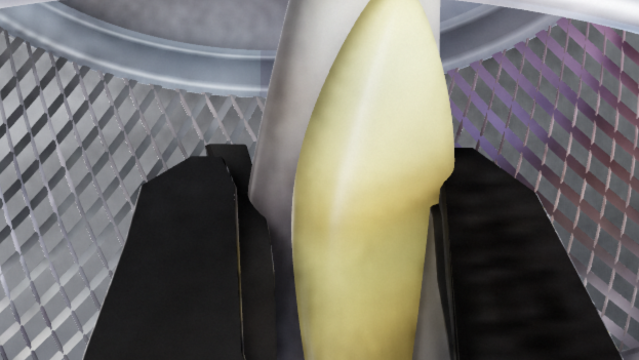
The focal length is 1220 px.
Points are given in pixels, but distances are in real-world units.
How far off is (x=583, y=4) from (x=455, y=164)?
0.050 m

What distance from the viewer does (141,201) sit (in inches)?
4.33

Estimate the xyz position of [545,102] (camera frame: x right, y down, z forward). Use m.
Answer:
(0.028, -0.010, 0.152)

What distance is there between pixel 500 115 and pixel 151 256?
94mm

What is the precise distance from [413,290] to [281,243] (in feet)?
0.048

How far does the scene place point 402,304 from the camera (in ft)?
0.390

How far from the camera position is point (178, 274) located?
0.103 m

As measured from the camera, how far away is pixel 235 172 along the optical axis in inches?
4.55

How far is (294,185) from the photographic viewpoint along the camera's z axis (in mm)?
110

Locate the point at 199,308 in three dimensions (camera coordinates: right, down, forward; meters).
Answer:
(-0.010, 0.011, 0.101)

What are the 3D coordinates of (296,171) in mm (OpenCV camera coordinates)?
(-2, -1, 109)

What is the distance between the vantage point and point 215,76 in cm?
16.6

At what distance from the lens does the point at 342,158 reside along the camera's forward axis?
106mm

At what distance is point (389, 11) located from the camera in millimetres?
101

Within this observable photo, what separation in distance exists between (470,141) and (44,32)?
70 mm

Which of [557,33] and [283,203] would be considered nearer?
[283,203]

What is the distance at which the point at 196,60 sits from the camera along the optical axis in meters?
0.166

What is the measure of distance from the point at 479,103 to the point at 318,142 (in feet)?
0.188

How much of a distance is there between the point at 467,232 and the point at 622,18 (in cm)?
4.4
